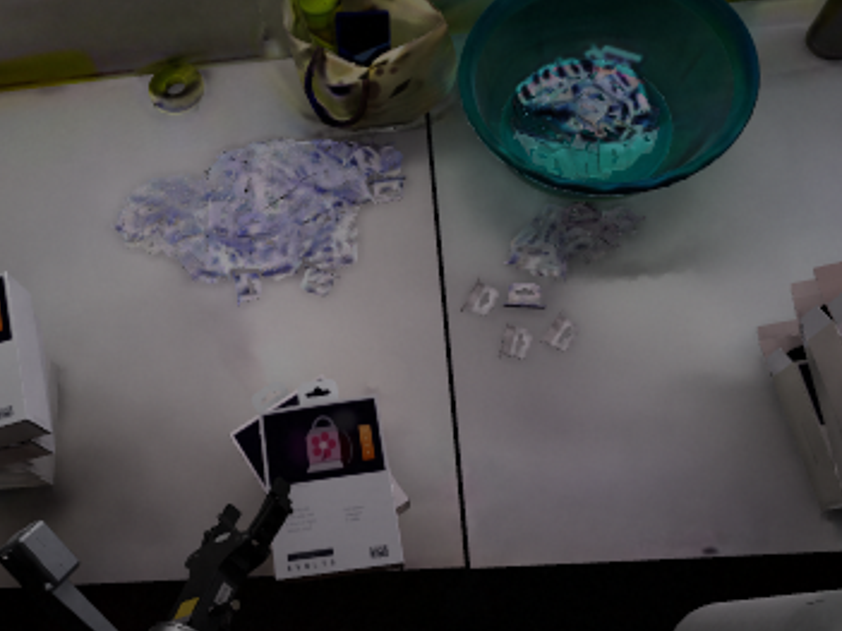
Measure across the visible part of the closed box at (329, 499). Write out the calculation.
Real size ≈ 19.6 cm
Edge pixels: (314, 382), (340, 575)
Size in pixels = √((340 − 314)² + (575 − 382)²) = 195 px
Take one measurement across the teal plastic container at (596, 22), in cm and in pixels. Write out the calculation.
Real size ≈ 34.5 cm
Edge pixels: (465, 115), (752, 38)
Size in pixels = √((752 − 465)² + (115 − 38)²) = 297 px
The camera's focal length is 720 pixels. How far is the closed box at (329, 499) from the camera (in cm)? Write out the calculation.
Distance from the camera = focal length × real size ÷ size in pixels = 720 × 19.6 ÷ 195 = 72.4 cm
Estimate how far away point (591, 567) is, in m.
1.300
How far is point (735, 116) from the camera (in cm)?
82.4
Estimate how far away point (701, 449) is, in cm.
83.5
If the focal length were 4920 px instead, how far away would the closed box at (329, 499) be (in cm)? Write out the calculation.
Distance from the camera = focal length × real size ÷ size in pixels = 4920 × 19.6 ÷ 195 = 494.5 cm
